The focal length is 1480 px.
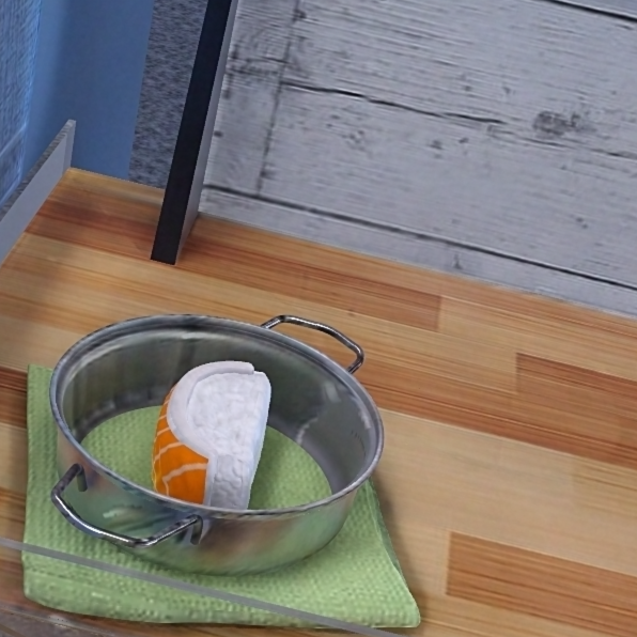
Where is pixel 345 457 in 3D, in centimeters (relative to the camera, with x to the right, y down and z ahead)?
(0.8, 4.3, 45.3)

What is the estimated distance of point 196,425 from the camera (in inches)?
16.41

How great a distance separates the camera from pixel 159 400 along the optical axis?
0.472 meters

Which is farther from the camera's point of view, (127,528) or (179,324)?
(179,324)

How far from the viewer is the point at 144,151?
1882 millimetres

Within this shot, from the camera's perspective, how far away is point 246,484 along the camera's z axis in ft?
1.342

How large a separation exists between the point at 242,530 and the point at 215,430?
34 mm

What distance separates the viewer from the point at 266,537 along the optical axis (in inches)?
15.71

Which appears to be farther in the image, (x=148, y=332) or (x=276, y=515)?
(x=148, y=332)

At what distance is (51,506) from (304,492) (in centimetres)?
7.7

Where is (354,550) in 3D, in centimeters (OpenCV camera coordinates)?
(1.0, 6.7, 42.8)

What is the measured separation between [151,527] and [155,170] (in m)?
1.473

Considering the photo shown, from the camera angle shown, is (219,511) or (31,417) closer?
(219,511)

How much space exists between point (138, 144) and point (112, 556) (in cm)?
152.7

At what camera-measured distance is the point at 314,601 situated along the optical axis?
1.333ft

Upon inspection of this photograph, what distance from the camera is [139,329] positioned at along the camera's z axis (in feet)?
1.502

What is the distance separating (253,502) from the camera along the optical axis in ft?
1.436
